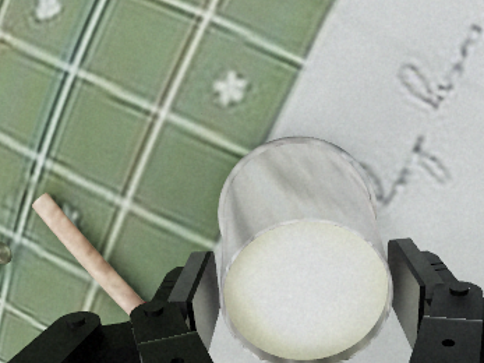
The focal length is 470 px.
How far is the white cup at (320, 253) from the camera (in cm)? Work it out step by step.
Real size ≈ 4.9 cm
Edge pixels: (222, 255), (384, 252)
Size in pixels = √((384 - 222)² + (255 - 252)²) = 162 px
Distance from the camera = focal length × real size / size in pixels = 470 × 4.9 / 162 = 14.2 cm
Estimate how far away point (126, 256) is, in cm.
22.2
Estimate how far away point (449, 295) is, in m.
0.102
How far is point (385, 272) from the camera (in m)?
0.136
